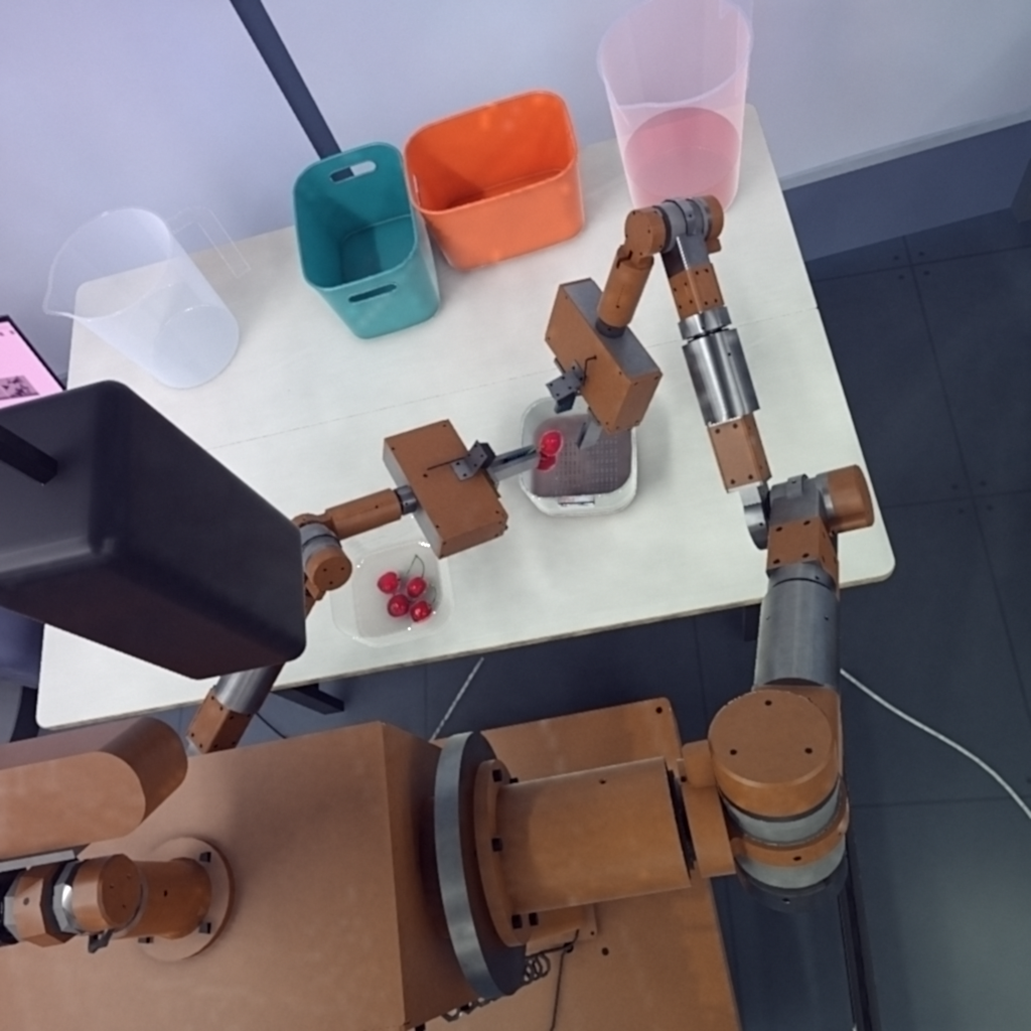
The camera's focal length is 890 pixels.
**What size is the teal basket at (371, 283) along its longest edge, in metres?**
0.28 m or so.

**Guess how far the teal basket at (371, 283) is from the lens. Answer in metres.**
Roughly 1.26 m from the viewpoint.

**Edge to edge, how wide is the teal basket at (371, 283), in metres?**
Something like 0.20 m.

